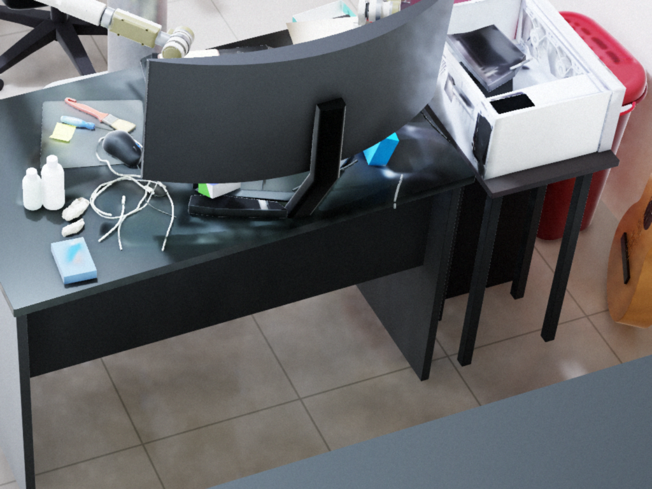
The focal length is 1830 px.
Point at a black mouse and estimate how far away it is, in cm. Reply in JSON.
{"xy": [113, 145], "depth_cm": 441.1}
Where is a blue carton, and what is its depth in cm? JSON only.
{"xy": [72, 267], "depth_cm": 411.4}
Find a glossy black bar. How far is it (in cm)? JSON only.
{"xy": [251, 209], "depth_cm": 429.7}
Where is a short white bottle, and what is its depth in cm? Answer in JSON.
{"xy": [34, 192], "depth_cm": 423.6}
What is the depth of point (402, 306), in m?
4.988
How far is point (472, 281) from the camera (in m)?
4.860
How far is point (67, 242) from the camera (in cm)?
417.0
